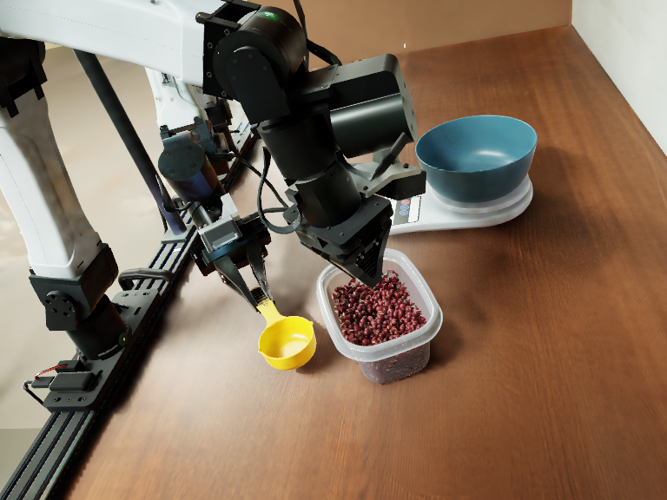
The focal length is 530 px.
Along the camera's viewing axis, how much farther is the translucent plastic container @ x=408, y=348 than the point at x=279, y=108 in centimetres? By about 12.6 centimetres.
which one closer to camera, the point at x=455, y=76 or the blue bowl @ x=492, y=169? Closer: the blue bowl @ x=492, y=169
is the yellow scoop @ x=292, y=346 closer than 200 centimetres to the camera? yes
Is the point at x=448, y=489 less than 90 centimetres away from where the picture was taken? yes
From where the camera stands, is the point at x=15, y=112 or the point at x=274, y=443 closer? That's the point at x=15, y=112.
